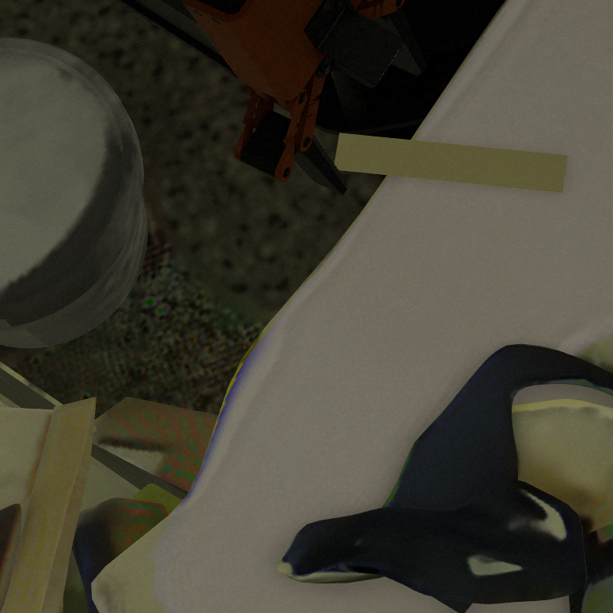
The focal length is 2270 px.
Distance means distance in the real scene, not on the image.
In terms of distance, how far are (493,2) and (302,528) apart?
61.7cm

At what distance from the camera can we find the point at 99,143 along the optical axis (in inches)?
82.30

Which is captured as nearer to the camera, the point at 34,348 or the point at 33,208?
the point at 33,208

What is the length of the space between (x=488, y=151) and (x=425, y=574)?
285 millimetres

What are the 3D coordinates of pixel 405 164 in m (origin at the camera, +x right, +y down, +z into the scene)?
(0.063, -0.090, 1.438)

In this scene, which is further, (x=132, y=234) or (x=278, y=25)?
(x=132, y=234)

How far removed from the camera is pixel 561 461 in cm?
136.5

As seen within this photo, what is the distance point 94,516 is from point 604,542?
51.3cm

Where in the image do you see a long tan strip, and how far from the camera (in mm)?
(63,478), 1672 mm

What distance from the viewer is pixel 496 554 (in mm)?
1324

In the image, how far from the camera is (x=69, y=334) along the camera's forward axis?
2195mm

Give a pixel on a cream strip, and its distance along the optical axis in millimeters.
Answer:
(443, 164), 1434 millimeters

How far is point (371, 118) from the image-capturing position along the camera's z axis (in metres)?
1.97

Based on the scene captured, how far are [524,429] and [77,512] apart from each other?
424mm

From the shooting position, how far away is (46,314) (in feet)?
6.77

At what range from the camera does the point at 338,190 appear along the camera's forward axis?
122.7 cm

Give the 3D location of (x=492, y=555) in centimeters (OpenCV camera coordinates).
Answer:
(10.9, 14.6, 132.3)

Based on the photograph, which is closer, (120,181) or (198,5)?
(198,5)

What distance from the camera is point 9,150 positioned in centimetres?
210.1
